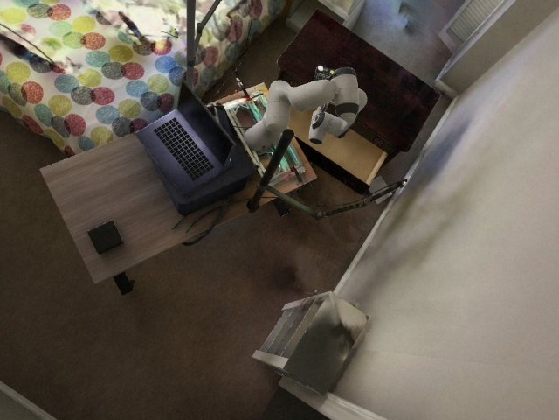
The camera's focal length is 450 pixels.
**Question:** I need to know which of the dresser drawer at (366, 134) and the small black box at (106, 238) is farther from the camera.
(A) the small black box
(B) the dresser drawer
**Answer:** B

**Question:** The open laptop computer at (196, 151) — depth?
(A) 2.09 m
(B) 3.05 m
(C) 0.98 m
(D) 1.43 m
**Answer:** A

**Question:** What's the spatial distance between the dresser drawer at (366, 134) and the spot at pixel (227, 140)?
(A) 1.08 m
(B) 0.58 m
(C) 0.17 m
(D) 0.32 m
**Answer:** A

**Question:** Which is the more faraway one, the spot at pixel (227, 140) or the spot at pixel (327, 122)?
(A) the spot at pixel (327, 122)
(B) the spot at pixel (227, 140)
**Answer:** A

